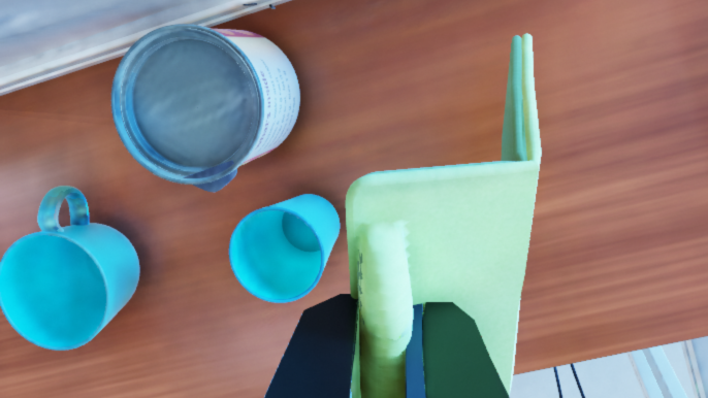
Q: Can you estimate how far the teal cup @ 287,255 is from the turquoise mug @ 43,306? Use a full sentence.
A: The actual distance between the turquoise mug @ 43,306 and the teal cup @ 287,255 is close to 4.8 in.
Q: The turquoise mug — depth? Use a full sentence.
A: The distance between the lens and the turquoise mug is 13.1 in.
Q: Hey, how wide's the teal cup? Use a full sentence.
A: The real-world width of the teal cup is close to 2.0 in.
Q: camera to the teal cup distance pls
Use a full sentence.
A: In camera coordinates, the teal cup has a depth of 12.8 in.
